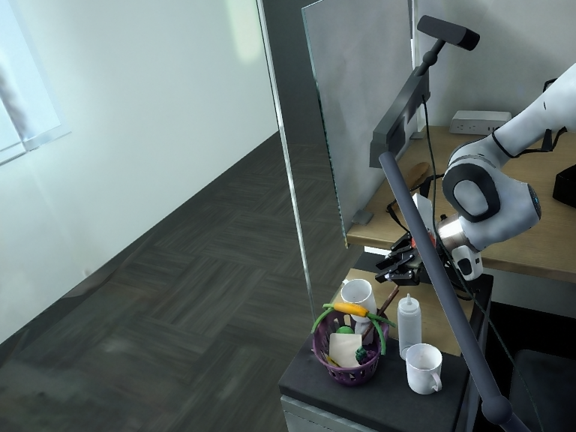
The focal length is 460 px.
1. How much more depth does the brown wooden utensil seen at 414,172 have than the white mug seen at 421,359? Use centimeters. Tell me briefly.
Roughly 34.2 centimetres.
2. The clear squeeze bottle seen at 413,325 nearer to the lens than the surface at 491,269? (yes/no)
yes
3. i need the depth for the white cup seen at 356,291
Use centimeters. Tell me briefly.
Roughly 110.9 centimetres from the viewpoint.
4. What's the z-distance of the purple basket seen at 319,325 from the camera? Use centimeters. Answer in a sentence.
I'd estimate 108.1 centimetres.
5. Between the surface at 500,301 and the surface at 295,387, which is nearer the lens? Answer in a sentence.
That's the surface at 295,387.
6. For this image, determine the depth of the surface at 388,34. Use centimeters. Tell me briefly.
Maybe 135.0 centimetres.
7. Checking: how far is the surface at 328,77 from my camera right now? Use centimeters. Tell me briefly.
Maybe 102.4 centimetres.
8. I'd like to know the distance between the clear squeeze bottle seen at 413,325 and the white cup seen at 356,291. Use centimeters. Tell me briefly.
Just about 16.5 centimetres.
